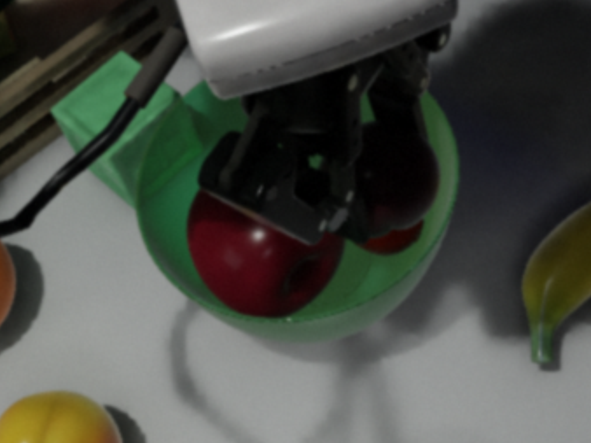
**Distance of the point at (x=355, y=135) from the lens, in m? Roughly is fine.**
About 0.36 meters from the camera.

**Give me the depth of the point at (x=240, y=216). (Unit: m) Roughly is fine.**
I'd estimate 0.47 meters.

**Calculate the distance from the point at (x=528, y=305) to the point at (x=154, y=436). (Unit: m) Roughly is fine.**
Just about 0.19 meters.

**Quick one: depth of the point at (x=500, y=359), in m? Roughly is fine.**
It's 0.49 meters away.

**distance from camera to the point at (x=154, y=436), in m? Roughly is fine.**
Approximately 0.50 meters.

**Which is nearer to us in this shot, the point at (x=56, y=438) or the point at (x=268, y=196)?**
Going with the point at (x=268, y=196).

